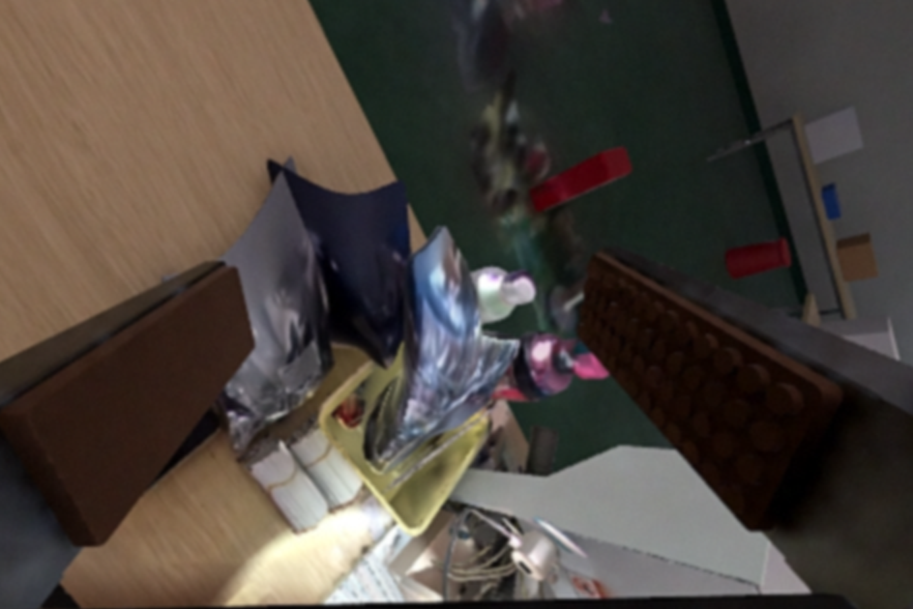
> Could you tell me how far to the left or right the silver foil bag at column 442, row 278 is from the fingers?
Right: 3.6 cm
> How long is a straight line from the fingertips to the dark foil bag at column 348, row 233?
Approximately 38.9 cm
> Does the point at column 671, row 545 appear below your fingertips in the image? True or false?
True
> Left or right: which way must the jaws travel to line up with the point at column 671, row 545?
Right
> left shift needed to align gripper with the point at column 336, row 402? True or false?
True
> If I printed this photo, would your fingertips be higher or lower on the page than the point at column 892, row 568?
Higher
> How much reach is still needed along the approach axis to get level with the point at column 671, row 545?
Approximately 12.8 cm
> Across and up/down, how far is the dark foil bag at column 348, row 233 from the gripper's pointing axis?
Left: 7.3 cm, then down: 6.2 cm
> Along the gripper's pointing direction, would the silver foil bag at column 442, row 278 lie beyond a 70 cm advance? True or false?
False
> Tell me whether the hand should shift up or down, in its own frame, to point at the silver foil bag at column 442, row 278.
Down
